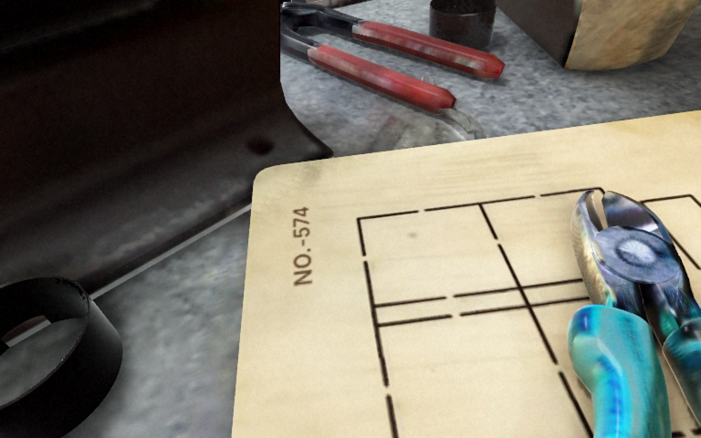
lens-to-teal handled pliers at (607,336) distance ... 10.3 centimeters
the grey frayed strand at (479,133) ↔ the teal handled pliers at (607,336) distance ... 12.3 centimeters
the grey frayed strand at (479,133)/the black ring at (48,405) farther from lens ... the grey frayed strand
